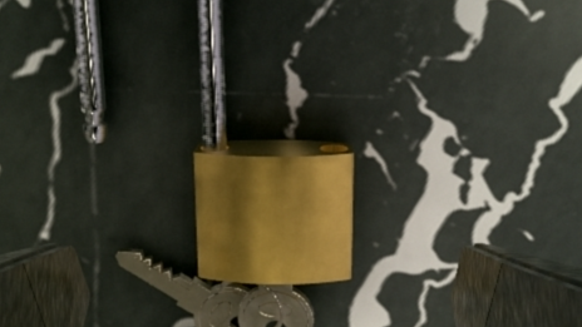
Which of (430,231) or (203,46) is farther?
(430,231)

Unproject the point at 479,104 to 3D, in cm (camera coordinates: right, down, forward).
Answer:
(3.7, -1.2, 15.2)

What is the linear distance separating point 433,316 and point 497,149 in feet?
0.131

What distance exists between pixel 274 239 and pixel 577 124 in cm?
6.4

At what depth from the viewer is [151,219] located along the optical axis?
0.527 ft

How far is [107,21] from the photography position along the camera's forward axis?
146 mm

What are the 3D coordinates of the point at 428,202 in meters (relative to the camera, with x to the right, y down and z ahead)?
(0.028, 0.008, 0.159)

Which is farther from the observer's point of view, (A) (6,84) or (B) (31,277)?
(A) (6,84)

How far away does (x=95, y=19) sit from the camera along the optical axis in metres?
0.141

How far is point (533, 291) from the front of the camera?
0.075m

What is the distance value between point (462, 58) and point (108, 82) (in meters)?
0.069

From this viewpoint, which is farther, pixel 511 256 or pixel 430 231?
pixel 430 231

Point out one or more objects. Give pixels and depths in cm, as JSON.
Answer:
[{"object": "brass padlock", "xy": [290, 239], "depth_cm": 14.7}]

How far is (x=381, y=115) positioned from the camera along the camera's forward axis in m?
0.153

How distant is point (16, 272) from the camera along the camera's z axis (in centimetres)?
8.5

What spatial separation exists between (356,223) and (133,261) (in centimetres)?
4.7

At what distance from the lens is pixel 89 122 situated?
14.6cm

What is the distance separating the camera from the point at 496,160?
156 mm
